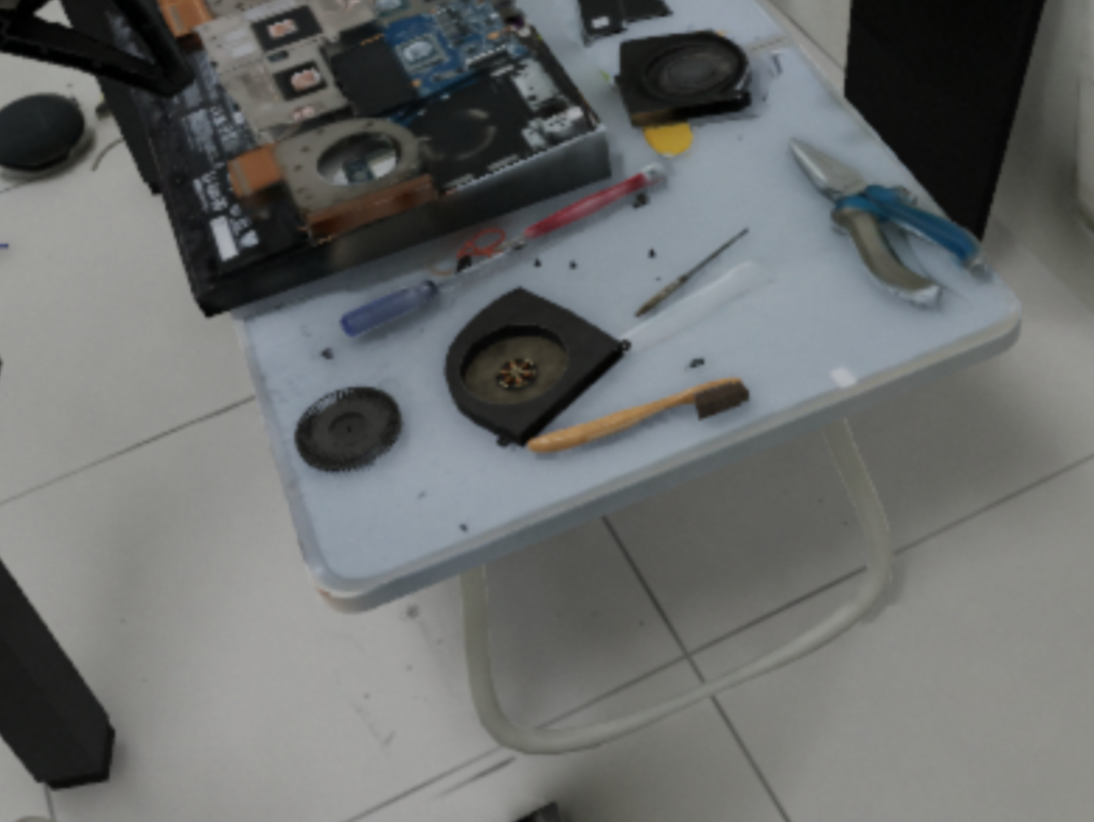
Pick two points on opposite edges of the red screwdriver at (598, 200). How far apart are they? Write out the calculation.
Physical size ≈ 11.6 cm
Edges: (496, 250), (664, 169)
Size in the image = √((664 - 496)² + (250 - 169)²) = 187 px
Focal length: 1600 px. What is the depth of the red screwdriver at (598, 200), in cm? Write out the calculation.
Distance from the camera = focal length · physical size / size in the image = 1600 · 11.6 / 187 = 99.3 cm
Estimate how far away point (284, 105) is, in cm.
103.7
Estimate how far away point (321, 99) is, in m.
1.04
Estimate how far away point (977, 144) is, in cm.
117.1
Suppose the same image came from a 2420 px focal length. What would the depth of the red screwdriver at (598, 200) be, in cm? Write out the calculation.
Distance from the camera = focal length · physical size / size in the image = 2420 · 11.6 / 187 = 150.1 cm
